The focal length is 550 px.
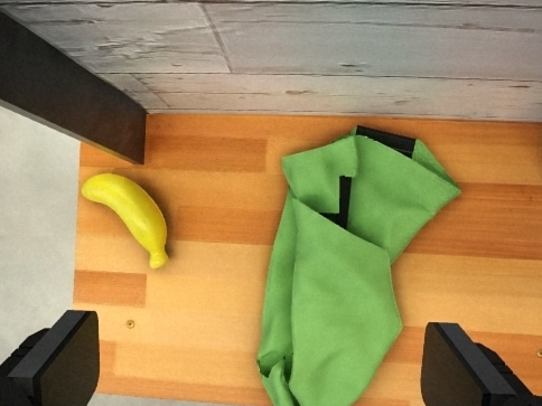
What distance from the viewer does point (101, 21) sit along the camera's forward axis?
0.262 meters

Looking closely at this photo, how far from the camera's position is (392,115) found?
0.449m

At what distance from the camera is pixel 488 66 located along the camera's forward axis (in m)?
0.308

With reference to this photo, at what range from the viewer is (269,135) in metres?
0.461

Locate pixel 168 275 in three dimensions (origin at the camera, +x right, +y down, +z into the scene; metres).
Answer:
(-0.088, 0.062, 0.467)

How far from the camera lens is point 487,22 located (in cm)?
24.5

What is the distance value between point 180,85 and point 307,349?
0.714 ft

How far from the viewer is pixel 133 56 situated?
0.316m

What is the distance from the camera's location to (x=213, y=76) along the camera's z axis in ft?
1.162

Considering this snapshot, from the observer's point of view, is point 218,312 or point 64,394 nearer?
point 64,394

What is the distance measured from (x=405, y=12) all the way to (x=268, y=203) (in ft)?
0.802

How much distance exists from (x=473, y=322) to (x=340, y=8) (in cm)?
30.6

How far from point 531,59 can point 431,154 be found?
6.19 inches

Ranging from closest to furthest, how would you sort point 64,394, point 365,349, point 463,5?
1. point 64,394
2. point 463,5
3. point 365,349

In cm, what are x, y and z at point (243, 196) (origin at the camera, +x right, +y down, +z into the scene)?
(-2.3, -0.6, 46.2)

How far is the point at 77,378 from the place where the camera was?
127 millimetres

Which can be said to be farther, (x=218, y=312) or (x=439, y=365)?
(x=218, y=312)
